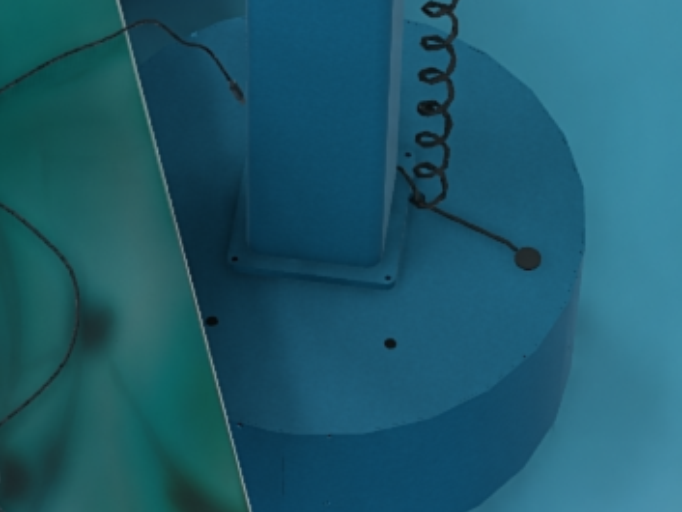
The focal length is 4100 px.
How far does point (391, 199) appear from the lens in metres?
4.31

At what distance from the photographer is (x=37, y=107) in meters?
3.84

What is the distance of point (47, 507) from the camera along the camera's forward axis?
3.59 meters

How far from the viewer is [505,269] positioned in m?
4.28

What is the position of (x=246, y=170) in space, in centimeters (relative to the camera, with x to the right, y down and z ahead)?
(-10.0, -9.0, 433.7)

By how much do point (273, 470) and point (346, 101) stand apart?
42.3 centimetres

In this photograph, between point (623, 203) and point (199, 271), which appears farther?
point (623, 203)

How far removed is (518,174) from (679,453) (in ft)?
1.25

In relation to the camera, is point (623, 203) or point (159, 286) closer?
point (159, 286)

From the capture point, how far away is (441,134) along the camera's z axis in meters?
4.38

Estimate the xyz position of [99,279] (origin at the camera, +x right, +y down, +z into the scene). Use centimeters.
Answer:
(-22.0, 2.1, 372.8)

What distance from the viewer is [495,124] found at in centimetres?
439.3

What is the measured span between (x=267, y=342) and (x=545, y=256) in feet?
1.02

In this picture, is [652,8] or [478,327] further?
[652,8]

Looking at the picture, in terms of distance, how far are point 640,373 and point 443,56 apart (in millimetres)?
427

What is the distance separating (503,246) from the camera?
4301 mm

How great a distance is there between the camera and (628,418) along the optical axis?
4.53 meters
